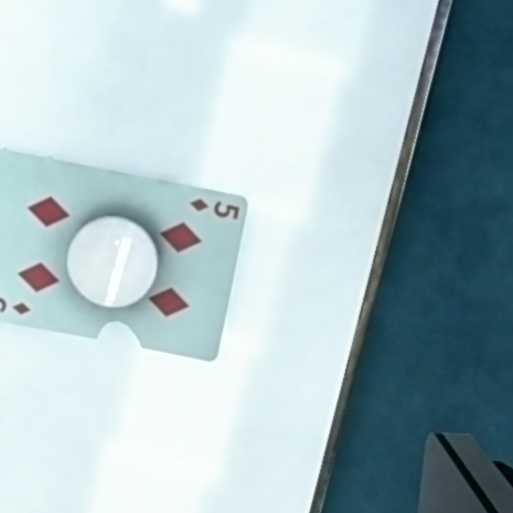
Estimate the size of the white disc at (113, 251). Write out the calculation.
Actual span ≈ 2.9 cm
Endpoints: (113, 216), (113, 307)
Apparent span = 307 - 216 = 91 px
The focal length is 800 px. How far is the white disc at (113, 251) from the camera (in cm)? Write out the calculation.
Depth = focal length * actual span / apparent span = 800 * 2.9 / 91 = 25.5 cm
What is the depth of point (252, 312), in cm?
26.6
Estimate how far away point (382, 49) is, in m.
0.249
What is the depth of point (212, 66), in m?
0.252
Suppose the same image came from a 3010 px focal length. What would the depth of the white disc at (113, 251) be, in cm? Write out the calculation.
Depth = focal length * actual span / apparent span = 3010 * 2.9 / 91 = 95.9 cm
